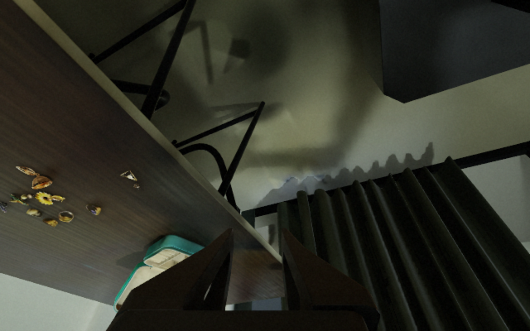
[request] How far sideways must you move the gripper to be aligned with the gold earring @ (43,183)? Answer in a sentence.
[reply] I need to move sideways to line up with the gold earring @ (43,183), and the move is 295 millimeters to the left.
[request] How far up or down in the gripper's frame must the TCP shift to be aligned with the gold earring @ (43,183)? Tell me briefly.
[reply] Shift 43 millimeters down.
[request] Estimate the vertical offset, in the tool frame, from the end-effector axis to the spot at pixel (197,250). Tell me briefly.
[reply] You'd move 212 millimeters down.
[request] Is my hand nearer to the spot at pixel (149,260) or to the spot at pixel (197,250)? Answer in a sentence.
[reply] From the fingertips, the nearer of the spot at pixel (149,260) and the spot at pixel (197,250) is the spot at pixel (197,250).
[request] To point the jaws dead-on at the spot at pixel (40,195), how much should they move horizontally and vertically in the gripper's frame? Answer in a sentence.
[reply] The gripper should go 317 millimeters to the left and 67 millimeters down.
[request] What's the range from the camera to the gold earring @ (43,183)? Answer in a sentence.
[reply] The distance between the lens and the gold earring @ (43,183) is 316 millimeters.
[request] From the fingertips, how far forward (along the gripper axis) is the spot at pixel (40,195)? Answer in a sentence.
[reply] Ignoring sideways offset, the spot at pixel (40,195) is ahead of the fingertips along the gripper's axis by 175 millimeters.
